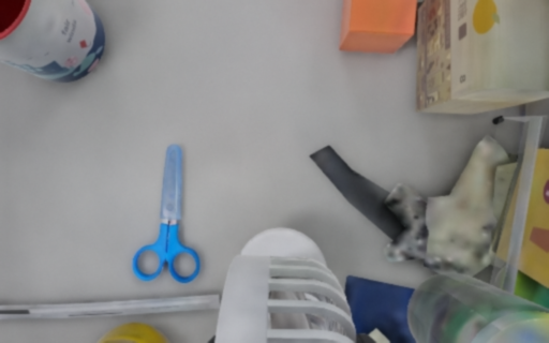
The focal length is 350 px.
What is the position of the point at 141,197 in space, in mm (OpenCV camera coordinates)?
(-124, 24, 327)

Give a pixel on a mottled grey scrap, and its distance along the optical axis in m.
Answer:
(410,209), 0.313 m

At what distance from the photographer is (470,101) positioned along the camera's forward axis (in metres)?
0.253

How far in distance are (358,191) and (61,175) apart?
0.902ft

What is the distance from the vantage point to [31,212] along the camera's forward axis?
329 mm

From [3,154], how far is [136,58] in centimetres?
15.4

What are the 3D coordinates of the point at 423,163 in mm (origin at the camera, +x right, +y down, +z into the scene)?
(135, -7, 321)

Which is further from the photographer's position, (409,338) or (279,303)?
(409,338)

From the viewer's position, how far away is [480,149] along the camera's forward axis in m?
0.302

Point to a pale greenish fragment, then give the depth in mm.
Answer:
[506,182], 279 mm

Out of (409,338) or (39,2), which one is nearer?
(39,2)

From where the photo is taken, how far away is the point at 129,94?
326 mm

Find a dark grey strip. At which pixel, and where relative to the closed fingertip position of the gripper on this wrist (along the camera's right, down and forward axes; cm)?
(364,202), offset (7.7, -2.6, 21.6)

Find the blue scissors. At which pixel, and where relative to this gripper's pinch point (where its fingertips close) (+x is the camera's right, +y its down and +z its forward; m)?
(162,245), offset (-0.106, 0.014, 0.216)

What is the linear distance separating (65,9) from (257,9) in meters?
0.155

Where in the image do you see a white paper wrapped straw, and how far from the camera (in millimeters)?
(42,311), 317 millimeters

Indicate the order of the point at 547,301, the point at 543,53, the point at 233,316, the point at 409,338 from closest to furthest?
the point at 233,316
the point at 543,53
the point at 547,301
the point at 409,338

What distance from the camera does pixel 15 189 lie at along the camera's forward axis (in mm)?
329

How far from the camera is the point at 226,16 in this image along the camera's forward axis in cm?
32.4

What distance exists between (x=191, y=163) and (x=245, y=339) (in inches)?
10.03

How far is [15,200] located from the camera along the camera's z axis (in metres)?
0.329

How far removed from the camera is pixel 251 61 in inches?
12.74
